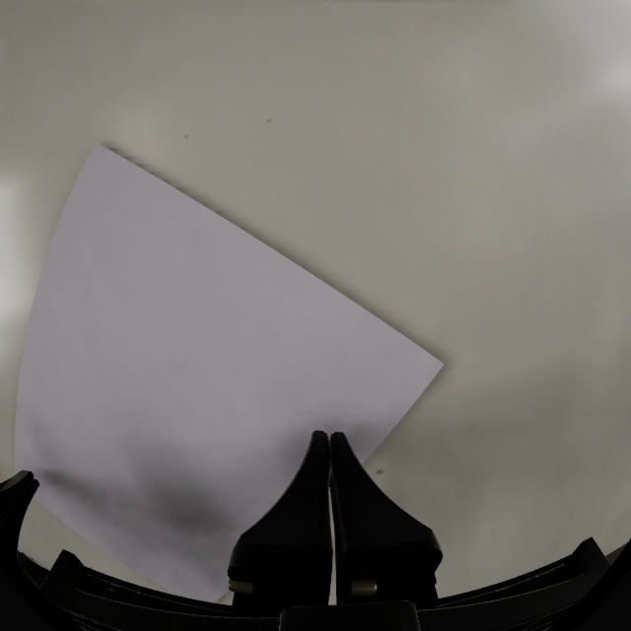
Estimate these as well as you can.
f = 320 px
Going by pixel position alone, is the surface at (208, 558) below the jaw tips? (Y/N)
Y

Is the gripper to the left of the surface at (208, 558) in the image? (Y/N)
N

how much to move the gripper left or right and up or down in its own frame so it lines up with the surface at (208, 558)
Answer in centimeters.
left 8.0cm, then down 12.0cm

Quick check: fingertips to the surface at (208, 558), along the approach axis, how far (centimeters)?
around 0.6cm

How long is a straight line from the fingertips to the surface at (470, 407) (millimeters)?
around 71mm

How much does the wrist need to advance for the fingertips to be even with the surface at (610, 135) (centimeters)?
around 2.1cm

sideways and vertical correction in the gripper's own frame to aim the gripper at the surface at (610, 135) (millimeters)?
right 156mm, then up 156mm

